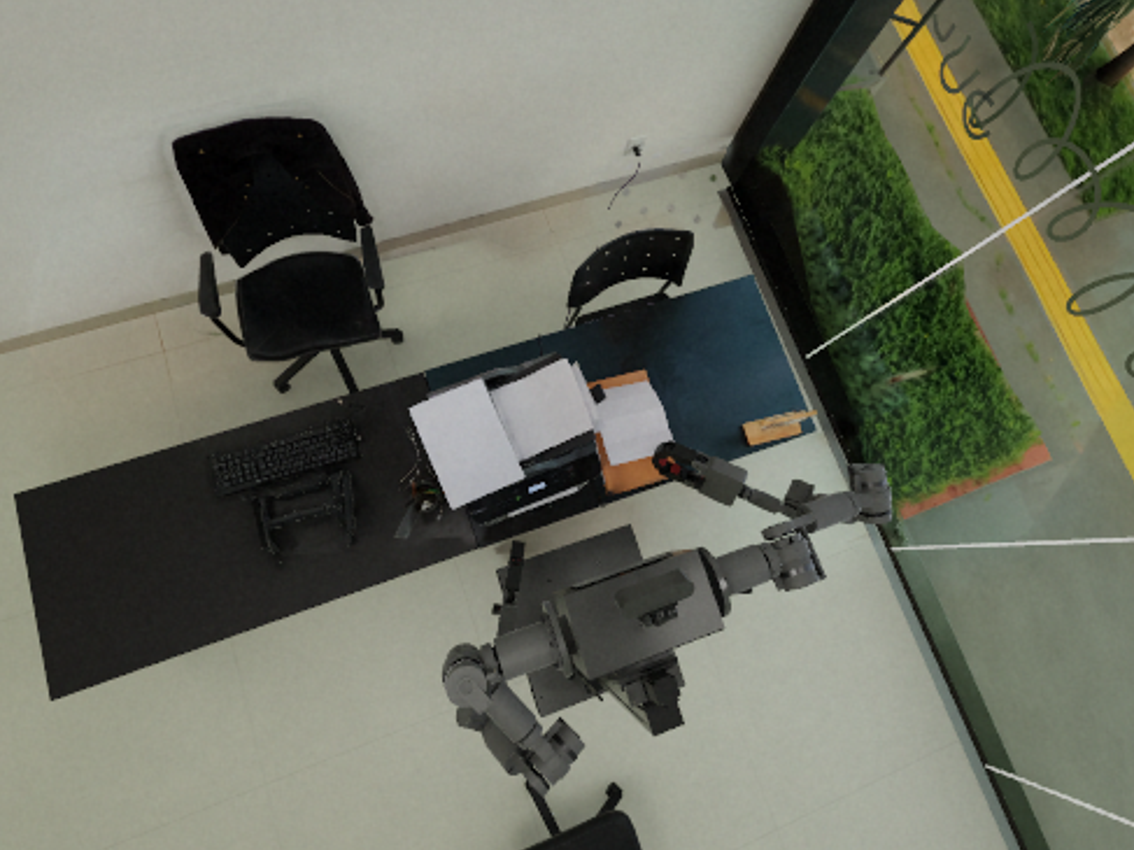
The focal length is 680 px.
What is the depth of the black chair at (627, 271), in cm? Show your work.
Physical size ≈ 46.9 cm
Edge pixels: (570, 288), (691, 253)
Apparent size = sqrt((691 - 570)^2 + (288 - 253)^2) = 126 px
Depth = focal length * physical size / apparent size = 680 * 46.9 / 126 = 253.1 cm
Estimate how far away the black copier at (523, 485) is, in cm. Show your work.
Physical size ≈ 39.8 cm
Edge pixels: (468, 510), (598, 453)
Apparent size = sqrt((598 - 468)^2 + (510 - 453)^2) = 142 px
Depth = focal length * physical size / apparent size = 680 * 39.8 / 142 = 190.6 cm
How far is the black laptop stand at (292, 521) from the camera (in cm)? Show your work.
Physical size ≈ 27.3 cm
Edge pixels: (256, 532), (353, 505)
Apparent size = sqrt((353 - 256)^2 + (532 - 505)^2) = 101 px
Depth = focal length * physical size / apparent size = 680 * 27.3 / 101 = 183.8 cm
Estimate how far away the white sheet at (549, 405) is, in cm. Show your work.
Physical size ≈ 23.3 cm
Edge pixels: (503, 426), (579, 393)
Apparent size = sqrt((579 - 503)^2 + (426 - 393)^2) = 83 px
Depth = focal length * physical size / apparent size = 680 * 23.3 / 83 = 190.9 cm
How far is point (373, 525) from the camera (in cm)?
205.3
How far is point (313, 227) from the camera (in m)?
2.453
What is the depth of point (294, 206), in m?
2.327
